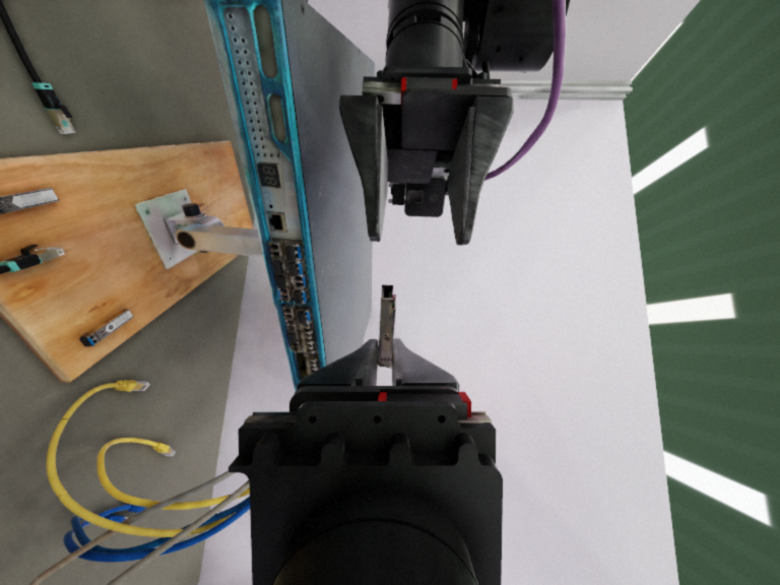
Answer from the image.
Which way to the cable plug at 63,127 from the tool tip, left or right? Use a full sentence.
Compared with the jaws, the cable plug at 63,127 is off to the left.

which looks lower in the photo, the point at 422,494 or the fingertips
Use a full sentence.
In the photo, the point at 422,494 appears lower than the fingertips.

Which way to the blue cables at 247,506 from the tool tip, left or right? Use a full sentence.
Compared with the jaws, the blue cables at 247,506 are off to the left.

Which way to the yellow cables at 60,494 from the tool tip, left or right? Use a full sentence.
Compared with the jaws, the yellow cables at 60,494 are off to the left.

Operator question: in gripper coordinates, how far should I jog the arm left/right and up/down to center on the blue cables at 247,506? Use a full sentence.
The sideways and vertical offset from the gripper's axis to the blue cables at 247,506 is 14 cm left and 17 cm down.

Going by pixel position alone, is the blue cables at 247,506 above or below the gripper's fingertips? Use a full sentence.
The blue cables at 247,506 appears below the gripper's fingertips in the camera image.

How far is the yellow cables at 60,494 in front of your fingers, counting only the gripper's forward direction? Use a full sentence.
Looking down the gripper's axis, the fingertips are behind the yellow cables at 60,494 by 6 cm.

